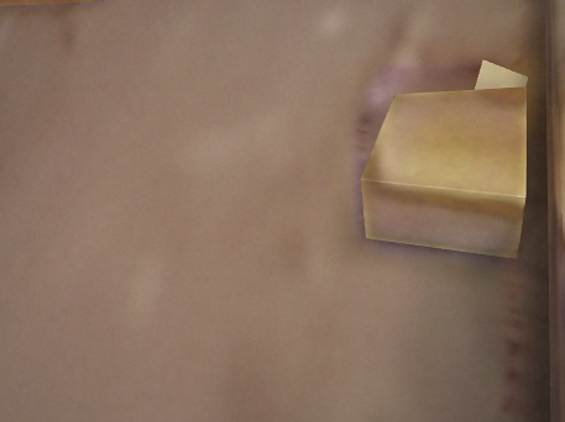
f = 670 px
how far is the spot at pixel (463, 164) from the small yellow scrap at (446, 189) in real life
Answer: 11 millimeters.
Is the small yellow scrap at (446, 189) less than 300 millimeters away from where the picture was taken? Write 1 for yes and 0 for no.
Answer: 1
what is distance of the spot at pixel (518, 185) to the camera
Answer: 174 millimeters.
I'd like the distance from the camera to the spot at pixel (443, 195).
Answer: 180 millimeters.
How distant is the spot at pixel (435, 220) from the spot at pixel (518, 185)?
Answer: 25 millimeters.
